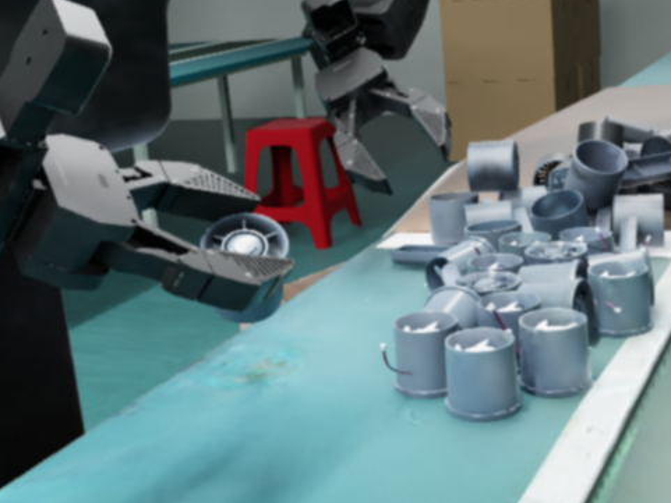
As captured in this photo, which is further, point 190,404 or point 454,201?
point 454,201

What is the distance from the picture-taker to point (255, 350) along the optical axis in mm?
1034

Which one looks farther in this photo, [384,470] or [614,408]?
[614,408]

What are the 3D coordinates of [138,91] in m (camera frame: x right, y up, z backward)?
(-0.181, 0.147, -1.007)

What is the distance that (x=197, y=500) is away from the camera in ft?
2.465

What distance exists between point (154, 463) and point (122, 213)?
9.77 inches

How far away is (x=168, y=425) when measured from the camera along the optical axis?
881 millimetres

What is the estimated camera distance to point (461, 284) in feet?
3.273

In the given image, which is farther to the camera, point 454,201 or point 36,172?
point 454,201

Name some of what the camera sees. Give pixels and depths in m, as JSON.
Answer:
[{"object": "gray housing", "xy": [613, 172], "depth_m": 1.264}, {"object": "gray cylinder", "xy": [409, 347], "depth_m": 0.878}]

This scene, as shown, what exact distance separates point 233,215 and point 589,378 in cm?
31.6

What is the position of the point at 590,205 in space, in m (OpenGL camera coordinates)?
(0.290, 0.052, -1.242)

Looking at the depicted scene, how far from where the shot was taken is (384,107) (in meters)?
1.211

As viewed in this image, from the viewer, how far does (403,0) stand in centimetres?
128.9

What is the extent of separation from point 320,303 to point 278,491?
41.9cm

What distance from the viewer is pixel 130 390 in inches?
113.47

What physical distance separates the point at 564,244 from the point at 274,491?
0.464 m

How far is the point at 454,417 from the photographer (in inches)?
33.13
